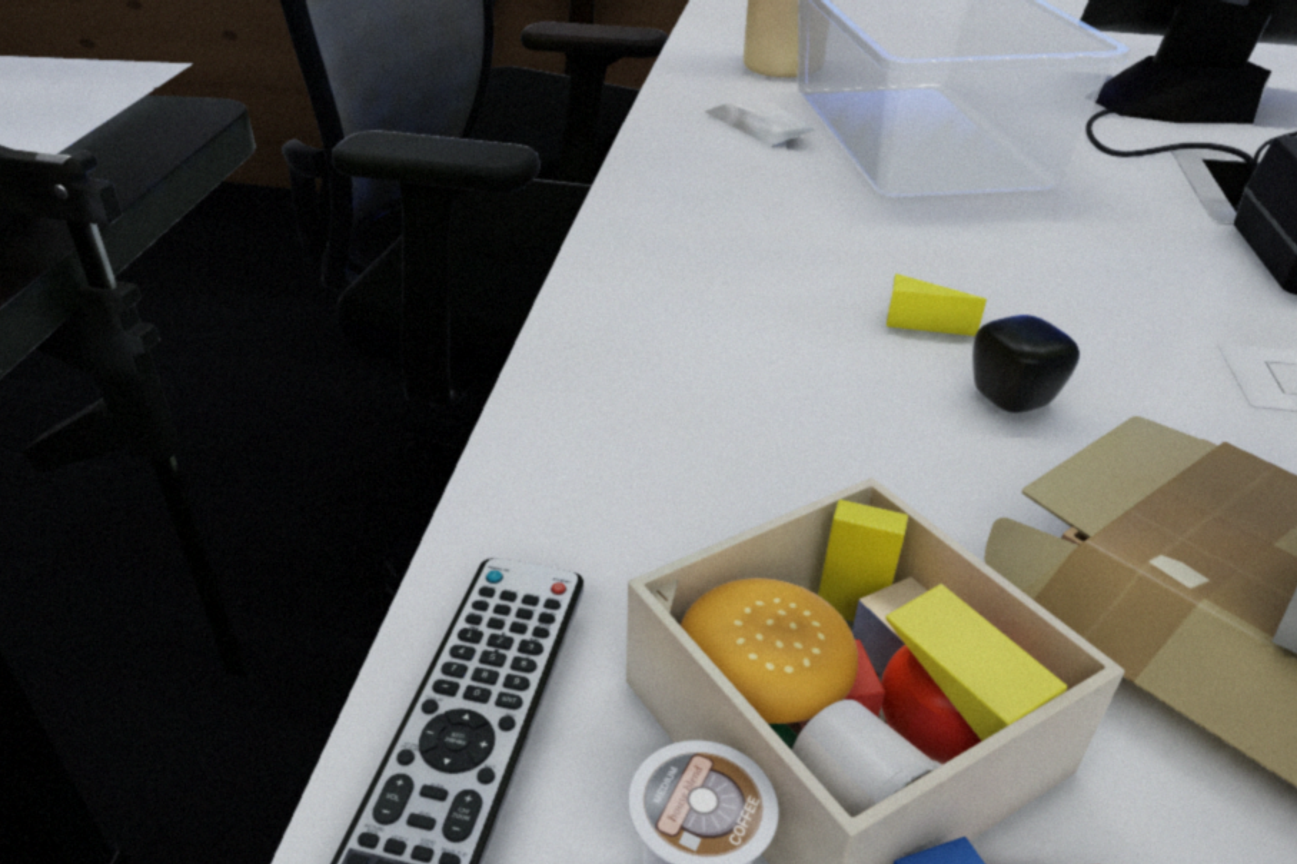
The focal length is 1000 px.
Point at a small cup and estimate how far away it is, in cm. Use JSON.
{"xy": [702, 793], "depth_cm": 34.4}
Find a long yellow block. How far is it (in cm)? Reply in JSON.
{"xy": [1005, 680], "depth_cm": 36.1}
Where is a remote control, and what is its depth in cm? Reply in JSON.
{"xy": [445, 787], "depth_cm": 37.6}
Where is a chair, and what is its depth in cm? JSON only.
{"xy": [419, 306], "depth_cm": 110.5}
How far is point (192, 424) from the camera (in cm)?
189.7
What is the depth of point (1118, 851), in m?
0.375
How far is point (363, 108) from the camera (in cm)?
124.1
